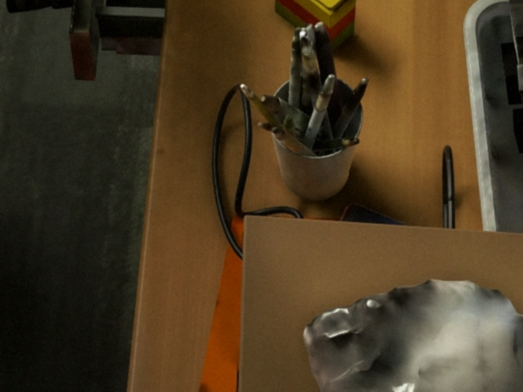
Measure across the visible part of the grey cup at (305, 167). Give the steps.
Physical span ~ 5.9 cm
Edges: (279, 164), (348, 174)
Span in the image = sqrt((348 - 279)**2 + (174 - 164)**2) = 70 px
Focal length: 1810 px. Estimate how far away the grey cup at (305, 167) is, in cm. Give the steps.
Depth = focal length * physical span / span in the image = 1810 * 5.9 / 70 = 152.6 cm
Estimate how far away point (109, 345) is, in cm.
239.9
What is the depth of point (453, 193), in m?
1.393
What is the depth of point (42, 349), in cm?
239.4
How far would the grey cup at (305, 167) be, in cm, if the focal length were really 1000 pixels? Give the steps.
Depth = focal length * physical span / span in the image = 1000 * 5.9 / 70 = 84.3 cm
